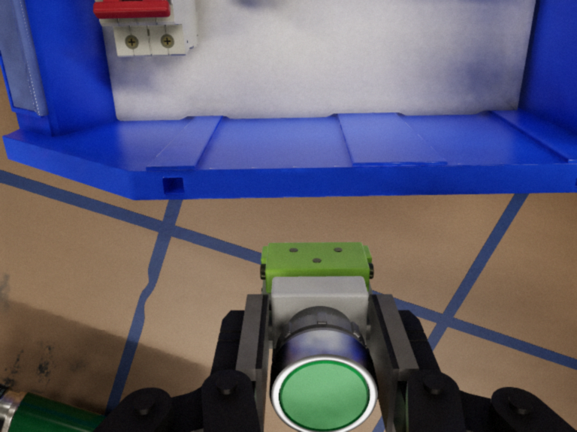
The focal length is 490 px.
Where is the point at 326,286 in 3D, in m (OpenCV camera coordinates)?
(0.012, 0.022, 0.155)

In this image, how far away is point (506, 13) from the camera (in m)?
0.292

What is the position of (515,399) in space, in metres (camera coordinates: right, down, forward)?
(0.051, 0.042, 0.111)

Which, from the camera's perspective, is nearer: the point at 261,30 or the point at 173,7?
the point at 173,7

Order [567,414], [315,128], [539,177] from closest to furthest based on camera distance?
[539,177], [315,128], [567,414]

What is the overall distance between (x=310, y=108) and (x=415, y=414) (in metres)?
0.233

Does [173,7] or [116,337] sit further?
[116,337]

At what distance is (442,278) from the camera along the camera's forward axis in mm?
395

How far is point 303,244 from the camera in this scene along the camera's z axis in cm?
18.1

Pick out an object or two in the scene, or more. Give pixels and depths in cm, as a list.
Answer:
- push button switch [336, 280]: 15.8 cm

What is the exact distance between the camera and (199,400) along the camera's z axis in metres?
0.120

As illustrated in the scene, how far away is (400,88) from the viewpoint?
31.0cm

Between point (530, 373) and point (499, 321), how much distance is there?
67 millimetres

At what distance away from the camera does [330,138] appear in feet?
0.872

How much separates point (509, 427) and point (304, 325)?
56mm

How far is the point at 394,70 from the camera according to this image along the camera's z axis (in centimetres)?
30.5

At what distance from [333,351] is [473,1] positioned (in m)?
0.249

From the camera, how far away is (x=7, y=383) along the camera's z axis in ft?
1.437
